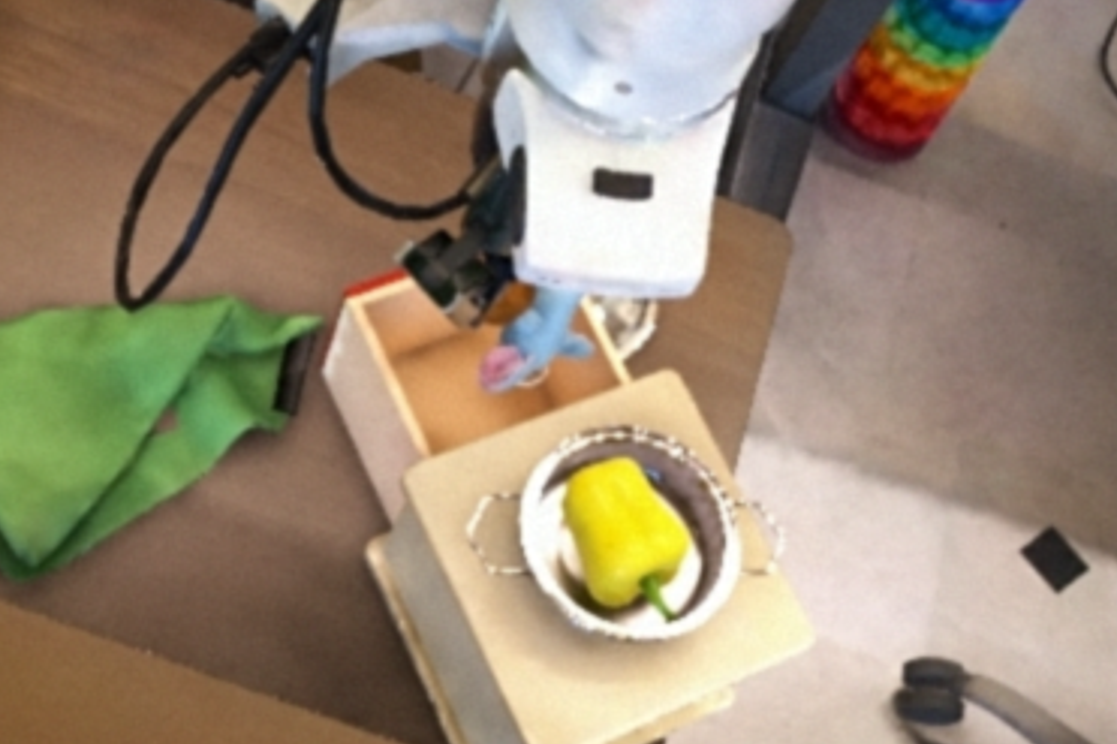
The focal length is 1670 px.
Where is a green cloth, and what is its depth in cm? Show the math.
Location: (76, 459)
Opposite edges: (22, 316), (63, 563)
Apparent size = √((63 − 22)² + (563 − 316)²) = 250 px
Actual size ≈ 12.8 cm
Distance from the camera = focal length × actual size / apparent size = 1670 × 12.8 / 250 = 85.5 cm
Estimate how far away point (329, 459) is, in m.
0.864
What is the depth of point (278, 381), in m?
0.871
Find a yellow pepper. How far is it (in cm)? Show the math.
Location: (612, 540)
Opposite edges: (603, 464), (655, 608)
Apparent size = √((655 − 603)² + (608 − 464)²) = 153 px
Actual size ≈ 6.7 cm
Distance from the camera = focal length × actual size / apparent size = 1670 × 6.7 / 153 = 73.1 cm
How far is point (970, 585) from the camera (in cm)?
171.3
